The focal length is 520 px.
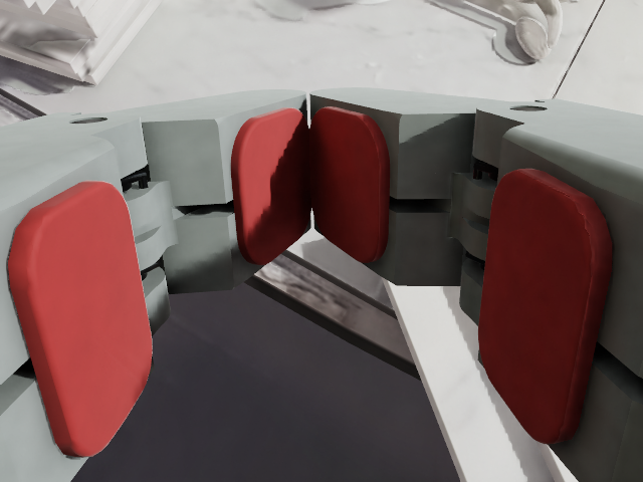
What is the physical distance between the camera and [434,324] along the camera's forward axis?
236 mm

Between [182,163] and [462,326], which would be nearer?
[182,163]

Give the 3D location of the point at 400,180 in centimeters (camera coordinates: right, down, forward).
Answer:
(1.5, -1.1, 9.5)

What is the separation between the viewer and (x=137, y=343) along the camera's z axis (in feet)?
0.230

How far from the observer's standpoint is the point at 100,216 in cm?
6.0

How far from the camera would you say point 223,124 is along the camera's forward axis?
0.304 feet

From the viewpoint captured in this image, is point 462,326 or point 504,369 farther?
point 462,326

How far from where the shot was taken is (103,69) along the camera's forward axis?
33.1 centimetres

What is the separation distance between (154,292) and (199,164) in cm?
2.4

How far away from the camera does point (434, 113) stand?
0.090 metres

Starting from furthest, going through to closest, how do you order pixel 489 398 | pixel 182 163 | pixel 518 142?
pixel 489 398, pixel 182 163, pixel 518 142

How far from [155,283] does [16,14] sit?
31.3 centimetres

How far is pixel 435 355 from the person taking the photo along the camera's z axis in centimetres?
23.0

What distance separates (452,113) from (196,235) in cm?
5.2

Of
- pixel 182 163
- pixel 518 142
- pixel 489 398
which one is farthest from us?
pixel 489 398

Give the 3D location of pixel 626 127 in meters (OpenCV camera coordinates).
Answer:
(0.040, -0.015, 0.068)

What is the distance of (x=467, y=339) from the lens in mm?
233

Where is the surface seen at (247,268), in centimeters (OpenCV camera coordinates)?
(-1.5, 0.6, 10.7)

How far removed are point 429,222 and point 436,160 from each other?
1.2cm

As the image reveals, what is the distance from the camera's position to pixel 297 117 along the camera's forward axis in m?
0.113

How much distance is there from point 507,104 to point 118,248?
6.6 cm

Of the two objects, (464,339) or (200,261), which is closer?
(200,261)

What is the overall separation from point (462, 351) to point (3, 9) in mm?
336
